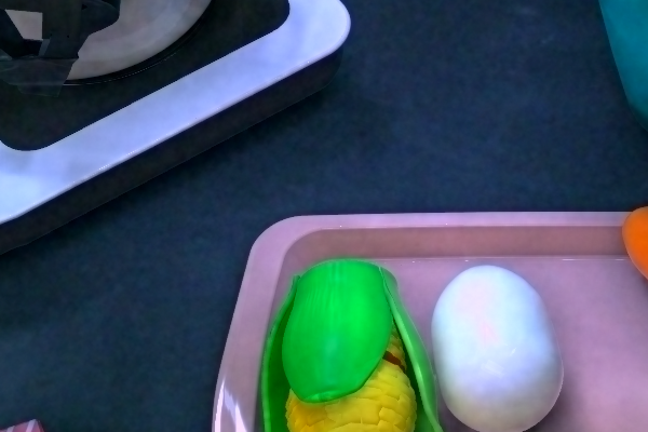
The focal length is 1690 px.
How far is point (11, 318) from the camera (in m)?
0.569
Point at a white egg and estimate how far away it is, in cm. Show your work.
Pixel: (487, 387)
Edge pixels: (434, 362), (556, 337)
Span in the image = √((556 - 434)² + (362 - 337)²) = 125 px
Real span ≈ 3.8 cm
Distance = focal length × real span / span in the image = 1690 × 3.8 / 125 = 51.4 cm
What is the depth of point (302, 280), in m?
0.531
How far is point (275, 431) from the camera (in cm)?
52.1
